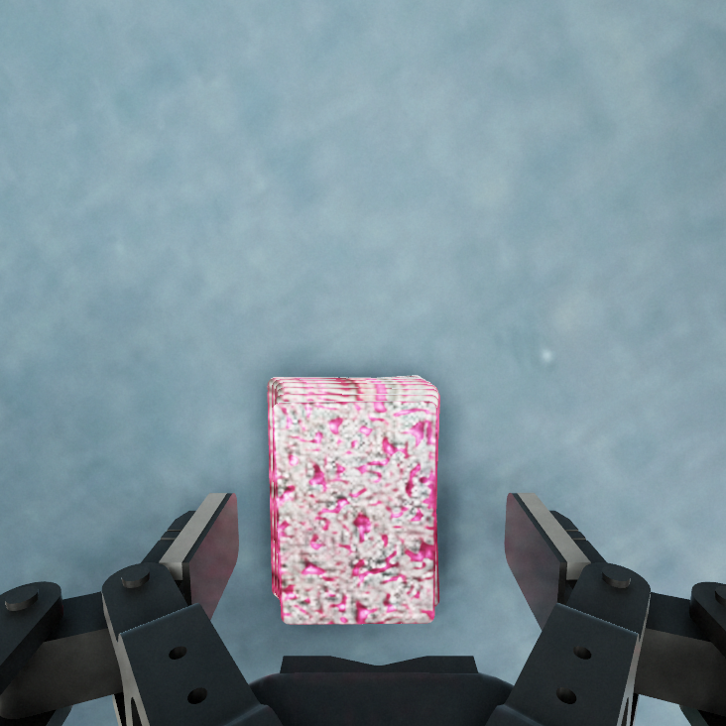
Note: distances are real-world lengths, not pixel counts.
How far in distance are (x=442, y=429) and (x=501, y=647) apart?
0.324 ft

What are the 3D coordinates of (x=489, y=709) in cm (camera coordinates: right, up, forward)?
(1.8, -4.9, 6.7)

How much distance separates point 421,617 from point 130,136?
20.7 centimetres

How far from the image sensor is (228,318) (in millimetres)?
178

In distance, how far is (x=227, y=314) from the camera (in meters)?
0.18

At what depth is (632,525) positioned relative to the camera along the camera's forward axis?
7.53 inches

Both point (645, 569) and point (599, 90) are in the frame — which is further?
point (645, 569)

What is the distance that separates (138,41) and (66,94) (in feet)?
0.10

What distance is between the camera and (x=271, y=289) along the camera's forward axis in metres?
0.18

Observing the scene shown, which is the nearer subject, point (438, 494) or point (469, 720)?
point (469, 720)

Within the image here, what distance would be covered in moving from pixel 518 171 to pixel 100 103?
150 mm

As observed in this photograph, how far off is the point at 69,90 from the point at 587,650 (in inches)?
8.47

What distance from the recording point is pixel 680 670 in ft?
0.29

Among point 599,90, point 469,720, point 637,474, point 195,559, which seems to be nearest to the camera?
point 469,720

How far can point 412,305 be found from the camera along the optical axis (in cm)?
17.7

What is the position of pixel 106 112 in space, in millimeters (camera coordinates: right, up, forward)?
(-90, 88, 166)

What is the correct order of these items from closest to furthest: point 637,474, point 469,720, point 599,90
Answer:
point 469,720, point 599,90, point 637,474

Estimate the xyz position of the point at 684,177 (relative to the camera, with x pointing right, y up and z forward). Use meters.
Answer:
(0.115, 0.067, 0.168)

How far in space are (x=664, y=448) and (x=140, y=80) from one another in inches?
9.34

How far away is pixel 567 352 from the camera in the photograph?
179 mm

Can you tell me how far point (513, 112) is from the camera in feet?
0.54

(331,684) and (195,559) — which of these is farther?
(195,559)

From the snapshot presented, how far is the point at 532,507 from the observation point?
12.6 centimetres
